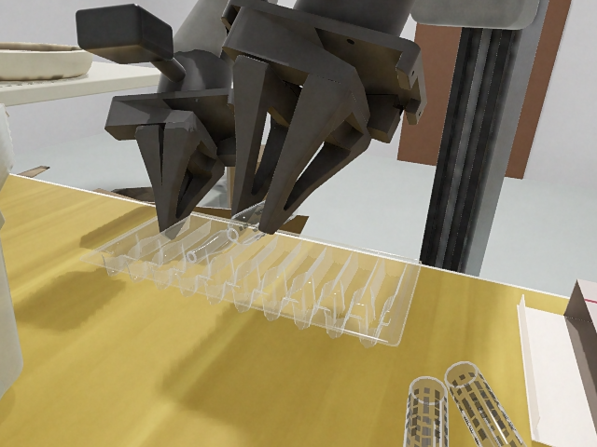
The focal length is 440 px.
Operator: In terms of distance from the camera, does the clear plastic vial tray near <365, 293> exceed pixel <426, 1>? True or false?
Robot: false
Operator: Is it the case that pixel <395, 102> is closer to the camera than pixel <211, 10>? True or false?
Robot: true
Operator: how much behind the glass vial near <248, 231> is pixel <167, 193>
Tell me briefly.
Robot: The front-to-back separation from the glass vial near <248, 231> back to pixel <167, 193> is 0.094m.
